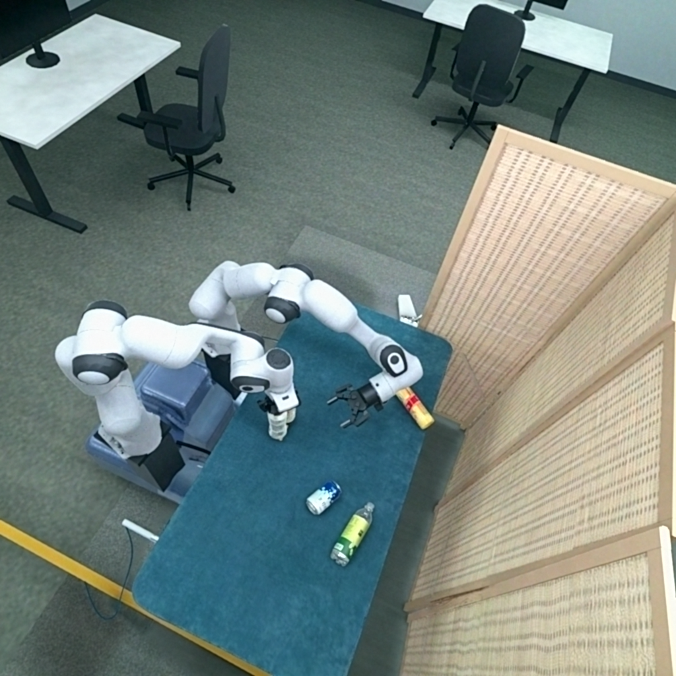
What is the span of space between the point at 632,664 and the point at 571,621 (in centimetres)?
19.7

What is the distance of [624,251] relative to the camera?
4.928 feet

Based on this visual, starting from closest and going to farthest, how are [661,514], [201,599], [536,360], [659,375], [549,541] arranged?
1. [661,514]
2. [659,375]
3. [549,541]
4. [201,599]
5. [536,360]

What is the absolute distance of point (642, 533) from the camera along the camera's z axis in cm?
79.7

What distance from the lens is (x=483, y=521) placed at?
65.18 inches

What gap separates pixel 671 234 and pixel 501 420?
1032 millimetres

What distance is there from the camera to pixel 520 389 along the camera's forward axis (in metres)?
1.987

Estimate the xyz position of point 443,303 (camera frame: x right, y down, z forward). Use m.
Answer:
(0.450, -0.148, 2.013)

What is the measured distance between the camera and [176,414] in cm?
184.2

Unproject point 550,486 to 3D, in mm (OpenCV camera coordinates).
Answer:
(572, 400, 1269)

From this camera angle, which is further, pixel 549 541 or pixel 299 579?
pixel 299 579

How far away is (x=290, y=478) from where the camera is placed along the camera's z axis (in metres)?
1.705

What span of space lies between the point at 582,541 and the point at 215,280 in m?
1.317

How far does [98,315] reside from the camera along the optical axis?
1.144 m

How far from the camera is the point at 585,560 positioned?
935 mm

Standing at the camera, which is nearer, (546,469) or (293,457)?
(546,469)

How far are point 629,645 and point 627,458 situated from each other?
0.357 m

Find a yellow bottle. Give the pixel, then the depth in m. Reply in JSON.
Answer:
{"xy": [423, 422], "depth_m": 1.837}
